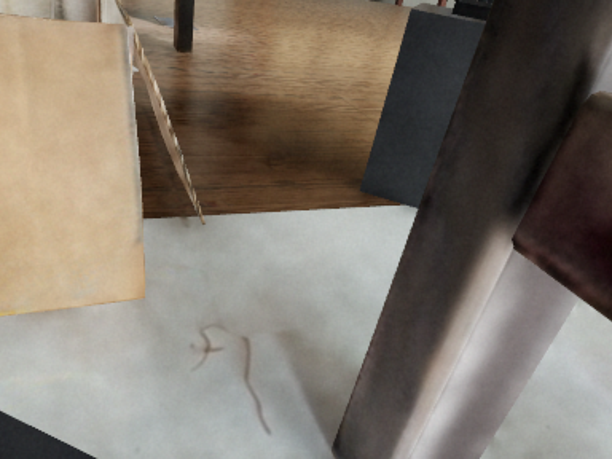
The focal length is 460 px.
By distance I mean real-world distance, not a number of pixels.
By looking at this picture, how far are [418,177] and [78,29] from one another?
1.277ft

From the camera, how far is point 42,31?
236 millimetres

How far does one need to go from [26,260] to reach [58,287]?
0.021 m

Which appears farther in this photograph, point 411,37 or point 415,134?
point 415,134

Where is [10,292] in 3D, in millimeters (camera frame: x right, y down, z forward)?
(-148, 32, 221)

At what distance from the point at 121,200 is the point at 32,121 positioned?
5.9 cm

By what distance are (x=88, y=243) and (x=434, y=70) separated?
0.385m

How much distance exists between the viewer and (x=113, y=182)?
0.247 meters

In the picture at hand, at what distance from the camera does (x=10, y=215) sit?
222mm

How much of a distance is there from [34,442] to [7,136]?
240mm

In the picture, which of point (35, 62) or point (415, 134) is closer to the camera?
point (35, 62)

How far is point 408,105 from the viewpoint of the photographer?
0.502m

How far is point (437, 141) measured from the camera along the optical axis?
51.1 centimetres

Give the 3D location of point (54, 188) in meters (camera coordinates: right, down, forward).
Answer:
(-0.131, -0.021, 0.232)

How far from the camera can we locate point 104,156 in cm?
24.5

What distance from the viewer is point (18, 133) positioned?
0.743ft

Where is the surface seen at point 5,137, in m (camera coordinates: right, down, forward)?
(-0.153, -0.047, 0.224)

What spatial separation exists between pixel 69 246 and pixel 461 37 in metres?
0.407

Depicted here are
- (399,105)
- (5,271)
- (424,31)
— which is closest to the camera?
(5,271)

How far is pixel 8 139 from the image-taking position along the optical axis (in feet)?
0.736

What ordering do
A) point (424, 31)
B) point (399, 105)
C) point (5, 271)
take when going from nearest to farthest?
point (5, 271) < point (424, 31) < point (399, 105)

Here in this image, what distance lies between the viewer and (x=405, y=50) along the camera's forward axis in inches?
18.83

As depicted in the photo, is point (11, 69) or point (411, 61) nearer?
point (11, 69)
